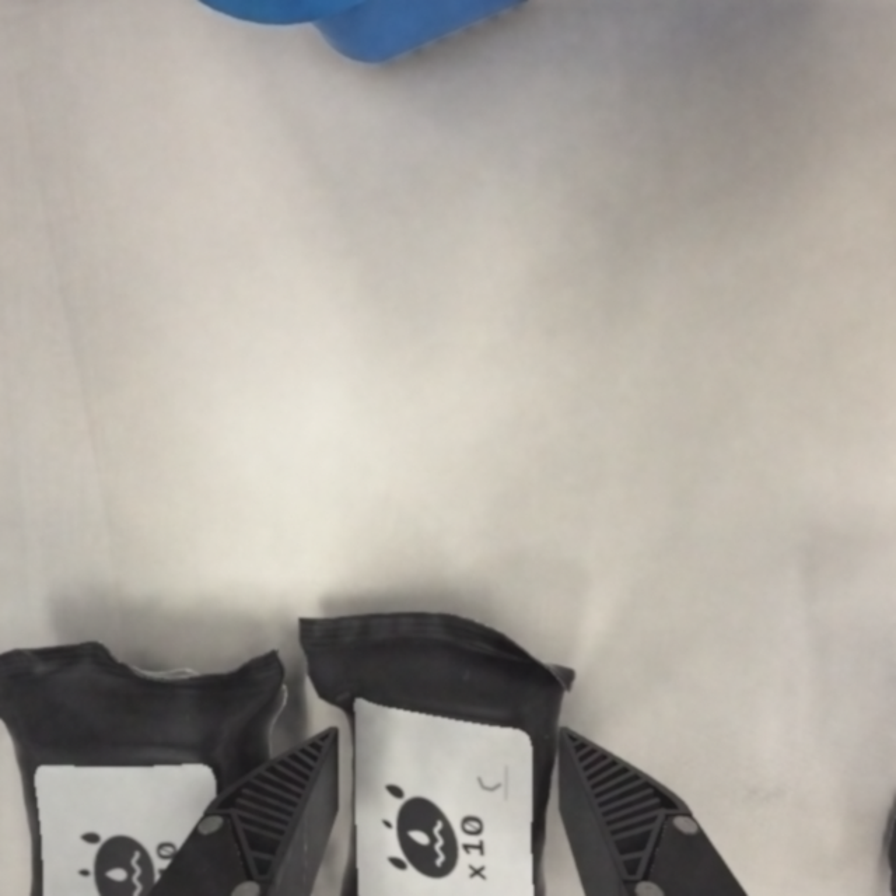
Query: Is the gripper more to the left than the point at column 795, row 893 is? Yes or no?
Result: yes
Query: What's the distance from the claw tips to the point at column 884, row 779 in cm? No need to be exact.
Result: about 16 cm
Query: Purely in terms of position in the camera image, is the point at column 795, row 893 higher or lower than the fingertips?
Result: lower
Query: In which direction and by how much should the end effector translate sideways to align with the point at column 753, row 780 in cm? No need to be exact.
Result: 11 cm to the right
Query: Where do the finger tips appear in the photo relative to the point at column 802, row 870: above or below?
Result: above
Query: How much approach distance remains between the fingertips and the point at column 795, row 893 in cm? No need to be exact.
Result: about 2 cm
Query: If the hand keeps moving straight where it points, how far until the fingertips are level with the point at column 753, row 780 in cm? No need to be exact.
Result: about 1 cm
